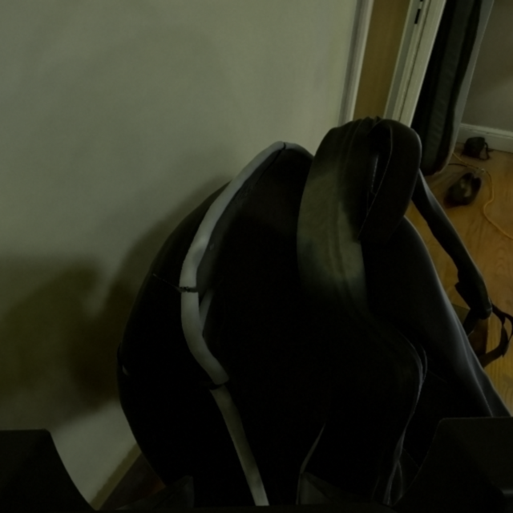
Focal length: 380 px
Prompt: you're the gripper. is point (384, 198) less than 100 millimetres from your fingertips? (Y/N)
Response: N

Prompt: how far do the fingers have to go forward to get to point (127, 86)
Response: around 215 millimetres

Prompt: Which side of the fingers is point (193, 312) on, and how far over?
Response: left 24 millimetres

Prompt: Does the end effector have to travel left to line up with point (127, 86)? (Y/N)
Response: Y

Prompt: How far must I push the gripper forward so the fingertips line up with point (193, 312)?
Response: around 57 millimetres

Prompt: Need the vertical delta between the gripper's pointing axis and point (193, 312) in tool coordinates.
Response: up 42 millimetres

